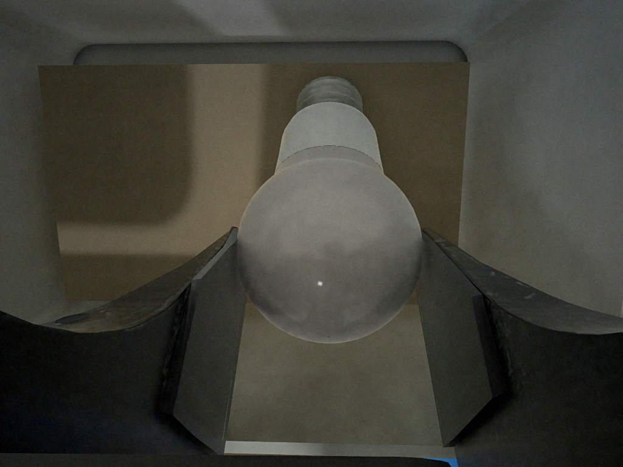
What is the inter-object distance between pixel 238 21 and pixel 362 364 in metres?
0.173

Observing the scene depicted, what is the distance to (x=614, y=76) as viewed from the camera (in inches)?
5.29

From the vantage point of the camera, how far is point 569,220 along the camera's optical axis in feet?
0.517

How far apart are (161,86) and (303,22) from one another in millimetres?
76

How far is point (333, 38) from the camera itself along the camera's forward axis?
0.828 feet

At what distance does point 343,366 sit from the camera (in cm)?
19.0

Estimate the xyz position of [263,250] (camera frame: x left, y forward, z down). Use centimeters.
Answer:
(1.3, 11.8, 0.4)

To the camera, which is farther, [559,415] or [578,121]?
[578,121]

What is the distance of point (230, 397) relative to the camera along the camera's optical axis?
126 millimetres

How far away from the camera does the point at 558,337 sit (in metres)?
0.062

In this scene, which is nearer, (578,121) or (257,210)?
(257,210)

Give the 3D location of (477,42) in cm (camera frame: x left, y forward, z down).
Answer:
(-8.7, 23.6, -10.0)

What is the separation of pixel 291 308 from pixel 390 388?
0.078 meters

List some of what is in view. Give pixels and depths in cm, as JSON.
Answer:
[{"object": "white light bulb", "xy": [354, 248], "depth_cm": 11.2}]

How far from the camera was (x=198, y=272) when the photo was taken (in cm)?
10.6

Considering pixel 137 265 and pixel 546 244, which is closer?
pixel 546 244

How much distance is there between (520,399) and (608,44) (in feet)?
0.391

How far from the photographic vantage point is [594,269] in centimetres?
14.4
